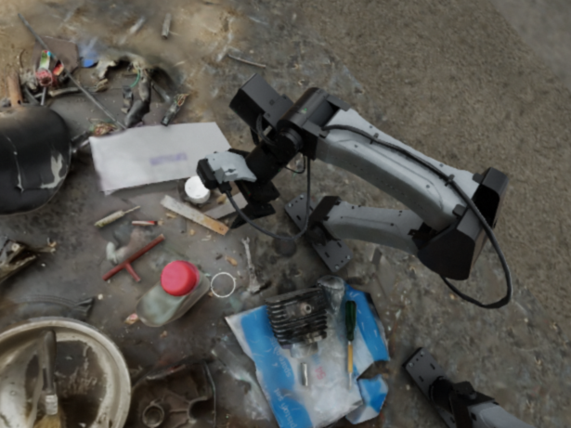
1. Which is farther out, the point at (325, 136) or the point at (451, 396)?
the point at (451, 396)
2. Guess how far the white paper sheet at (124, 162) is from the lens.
approx. 69.0 cm
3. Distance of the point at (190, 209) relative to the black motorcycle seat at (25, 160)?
approx. 31.1 cm
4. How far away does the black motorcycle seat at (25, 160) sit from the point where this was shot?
approx. 51.5 cm
